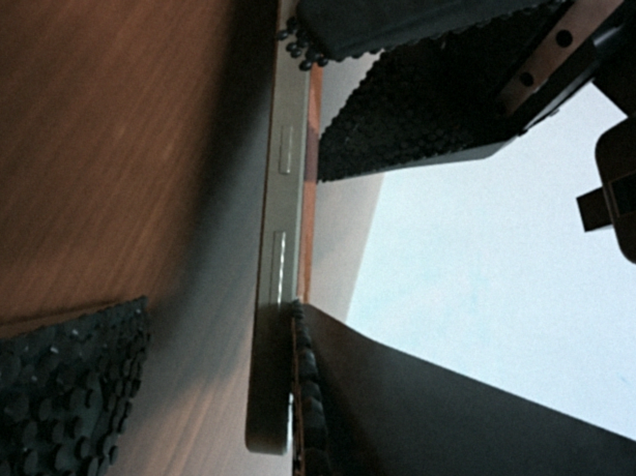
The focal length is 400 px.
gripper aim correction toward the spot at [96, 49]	left: 0.023 meters and up: 0.053 meters
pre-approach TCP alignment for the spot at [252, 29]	right: 0.003 meters and up: 0.066 meters
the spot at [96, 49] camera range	0.078 meters
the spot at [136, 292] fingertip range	0.031 meters
